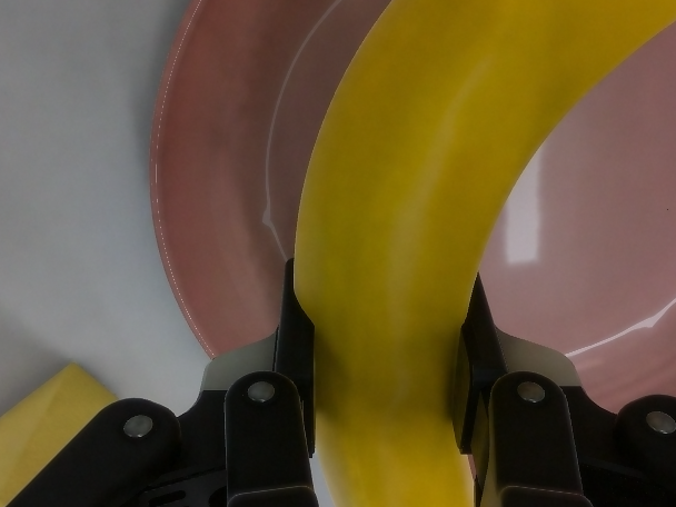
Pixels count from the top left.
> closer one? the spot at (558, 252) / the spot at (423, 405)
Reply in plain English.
Comparing how far the spot at (558, 252) and the spot at (423, 405) are from the camera, the nearer is the spot at (423, 405).
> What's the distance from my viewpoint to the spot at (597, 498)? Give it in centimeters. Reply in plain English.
The depth of the spot at (597, 498) is 10.7 cm.
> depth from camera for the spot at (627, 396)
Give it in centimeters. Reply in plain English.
The distance between the camera and the spot at (627, 396) comes out to 22.5 cm.
